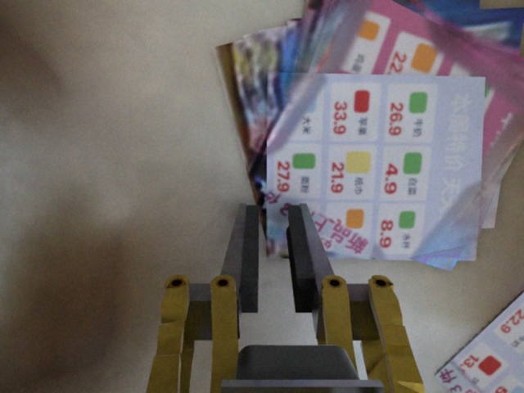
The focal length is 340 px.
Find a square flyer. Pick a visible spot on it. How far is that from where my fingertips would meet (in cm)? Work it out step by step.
Where the fingertips would meet: at (272, 220), depth ≈ 20.8 cm
Square flyer: at (414, 167), depth ≈ 21.5 cm
Forward = object depth − fingertip depth = 21.5 − 20.8 = 0.7 cm
Right of the fingertips ≈ 9.1 cm
Down from the fingertips ≈ -3.3 cm
Total distance = √(forward² + right² + down²) = √(0.7² + 9.1² + (-3.3)²) = 9.7 cm
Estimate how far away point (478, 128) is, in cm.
21.1
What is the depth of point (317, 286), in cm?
13.9
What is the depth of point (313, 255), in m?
0.158
